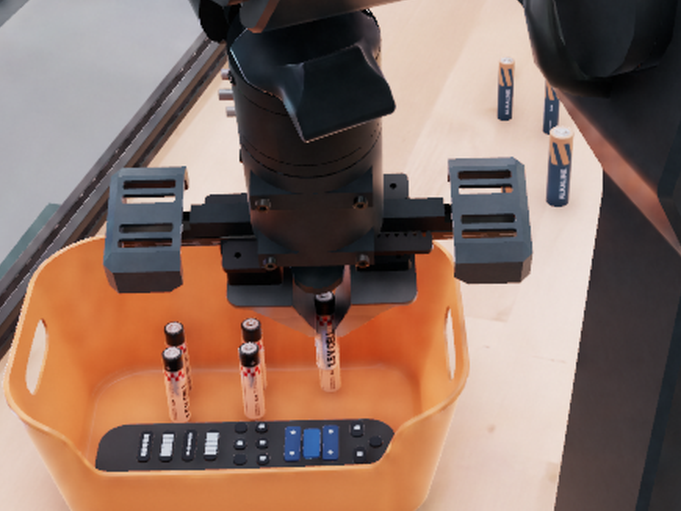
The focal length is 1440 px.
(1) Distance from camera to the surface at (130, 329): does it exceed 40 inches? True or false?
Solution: False.
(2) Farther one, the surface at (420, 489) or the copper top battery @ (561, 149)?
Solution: The copper top battery @ (561, 149).
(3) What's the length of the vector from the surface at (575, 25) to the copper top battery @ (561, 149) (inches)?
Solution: Approx. 24 inches.
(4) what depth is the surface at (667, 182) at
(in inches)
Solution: Approx. 10 inches.
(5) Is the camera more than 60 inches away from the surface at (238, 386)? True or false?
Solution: False.
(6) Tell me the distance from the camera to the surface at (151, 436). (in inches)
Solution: Approx. 27 inches.
